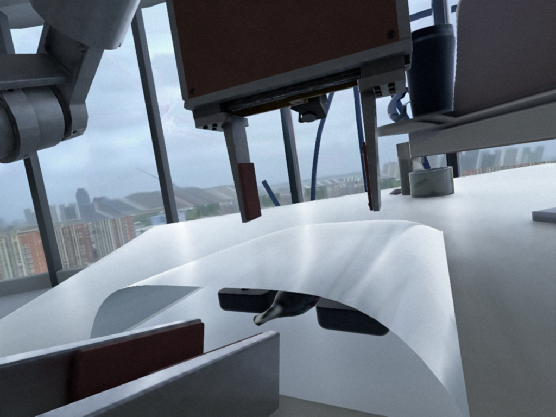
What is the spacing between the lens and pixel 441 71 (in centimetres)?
54.5

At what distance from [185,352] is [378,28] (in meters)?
0.18

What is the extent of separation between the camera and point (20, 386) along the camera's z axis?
7.1 centimetres

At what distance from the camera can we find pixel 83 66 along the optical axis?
0.29m

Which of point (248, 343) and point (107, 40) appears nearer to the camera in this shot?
point (248, 343)

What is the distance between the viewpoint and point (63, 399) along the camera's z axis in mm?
78

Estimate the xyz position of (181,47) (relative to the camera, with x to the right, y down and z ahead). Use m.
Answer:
(-0.067, -0.112, 0.219)

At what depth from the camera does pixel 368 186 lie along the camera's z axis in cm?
19.8

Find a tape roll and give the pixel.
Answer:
(442, 184)

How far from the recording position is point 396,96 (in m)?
0.61

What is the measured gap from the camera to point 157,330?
101 mm

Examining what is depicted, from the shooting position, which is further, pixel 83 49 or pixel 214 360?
pixel 83 49

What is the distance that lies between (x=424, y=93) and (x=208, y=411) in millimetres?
617

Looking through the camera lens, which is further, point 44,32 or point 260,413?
point 44,32

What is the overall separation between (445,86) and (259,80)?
1.576 ft

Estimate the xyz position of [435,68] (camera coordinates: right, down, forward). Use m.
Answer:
(0.273, -0.243, 0.545)

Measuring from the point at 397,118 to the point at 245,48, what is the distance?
48.1 centimetres

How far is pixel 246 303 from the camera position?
0.625 ft
